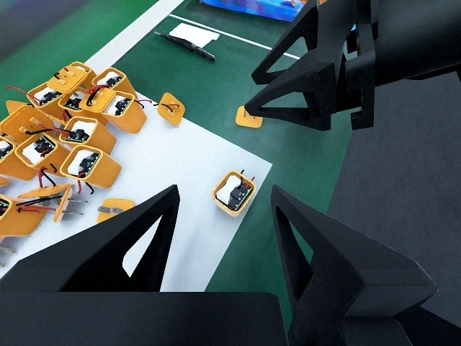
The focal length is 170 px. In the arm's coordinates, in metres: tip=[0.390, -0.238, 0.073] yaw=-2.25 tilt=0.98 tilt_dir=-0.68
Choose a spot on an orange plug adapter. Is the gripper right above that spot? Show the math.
Orange plug adapter: pixel (231, 196)
Where the gripper would land: (226, 202)
Error right in the image ~ 0.005 m
Error up in the image ~ 0.005 m
Image right, in the arm's axes = (cos(yaw), sin(yaw)) = (cos(-2.25), sin(-2.25)) = (-0.628, -0.778)
Image up, in the arm's axes = (-sin(yaw), cos(yaw)) = (0.778, -0.628)
Move = error right * image right + error up * image up = 0.005 * (-0.628, -0.778) + 0.005 * (0.778, -0.628) = (0.001, -0.007) m
Goal = tip + move = (0.390, -0.238) + (0.001, -0.007) = (0.391, -0.245) m
Distance to move = sqrt(0.001**2 + (-0.007)**2) = 0.007 m
Lined up (within 0.02 m)? 0.007 < 0.02, so yes
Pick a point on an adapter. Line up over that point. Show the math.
Adapter: pixel (34, 148)
Where the gripper would land: (226, 202)
Error right in the image ~ -0.192 m
Error up in the image ~ 0.053 m
Image right, in the arm's axes = (cos(yaw), sin(yaw)) = (cos(-2.25), sin(-2.25)) = (-0.628, -0.778)
Image up, in the arm's axes = (-sin(yaw), cos(yaw)) = (0.778, -0.628)
Move = error right * image right + error up * image up = -0.192 * (-0.628, -0.778) + 0.053 * (0.778, -0.628) = (0.162, 0.116) m
Goal = tip + move = (0.390, -0.238) + (0.162, 0.116) = (0.552, -0.122) m
Distance to move = sqrt(0.162**2 + 0.116**2) = 0.199 m
Lined up before the move (within 0.02 m)? 0.199 >= 0.02, so no
